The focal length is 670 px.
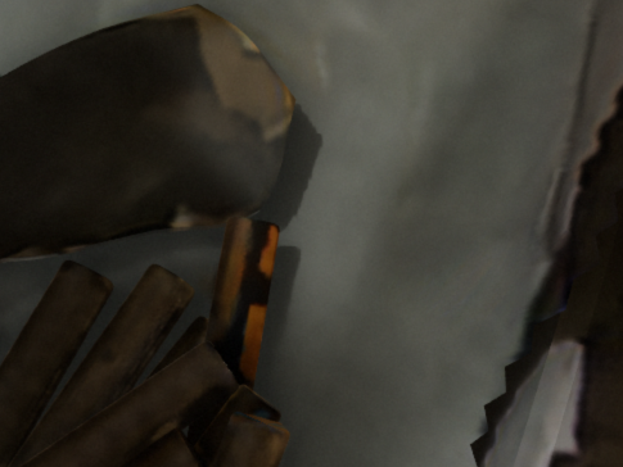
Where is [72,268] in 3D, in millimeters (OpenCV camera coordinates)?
(-73, 11, 204)

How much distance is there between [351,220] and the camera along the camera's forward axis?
222mm

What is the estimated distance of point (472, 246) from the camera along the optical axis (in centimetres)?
19.0

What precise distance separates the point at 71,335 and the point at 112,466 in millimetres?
41

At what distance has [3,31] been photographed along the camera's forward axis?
22.0 centimetres

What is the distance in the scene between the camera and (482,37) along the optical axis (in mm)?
216

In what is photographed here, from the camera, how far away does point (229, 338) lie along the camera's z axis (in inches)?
7.85

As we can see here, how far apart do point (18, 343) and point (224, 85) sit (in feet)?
0.34

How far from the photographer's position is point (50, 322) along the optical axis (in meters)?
0.20

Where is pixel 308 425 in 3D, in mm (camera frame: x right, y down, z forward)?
(-1, 59, 209)

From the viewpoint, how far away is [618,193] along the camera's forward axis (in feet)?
0.67

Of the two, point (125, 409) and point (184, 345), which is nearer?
point (125, 409)

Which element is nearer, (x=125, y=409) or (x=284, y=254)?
(x=125, y=409)

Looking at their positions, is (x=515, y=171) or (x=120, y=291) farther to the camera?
(x=120, y=291)

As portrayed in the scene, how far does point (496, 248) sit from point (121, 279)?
0.12 meters

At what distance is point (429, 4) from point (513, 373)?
123mm

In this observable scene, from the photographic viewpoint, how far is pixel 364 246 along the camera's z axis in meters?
0.21
